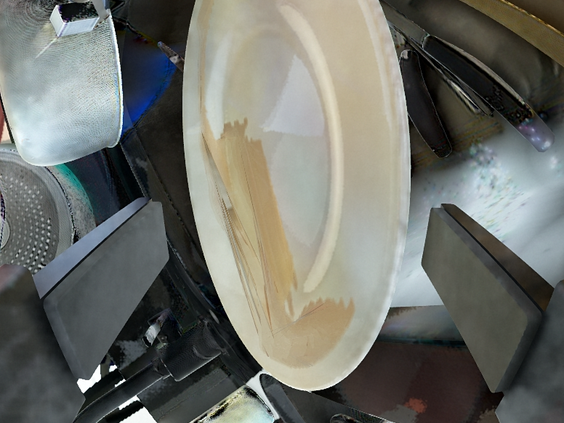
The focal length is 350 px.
1. How far are the black-handled knife at <490, 90> and the dark-handled utensil at <411, 74> from each other? Tell me briefly.
Best guess: 58 mm.
2. How far are the cream plate at <325, 190> and the wooden spoon at <555, 43> from each other? Tell me briefly.
Best guess: 146 mm.
3. How far are the surface at <53, 36> and the surface at <140, 224> from each other? Tell me briefly.
Best guess: 215 mm.
4. How far are the surface at <457, 269> and the surface at <170, 347> from each other? Tell me briefly.
Best guess: 337 mm.
5. How far are the surface at <325, 79> and the surface at <105, 110> from each other? Tell me briefly.
Best guess: 205 mm.
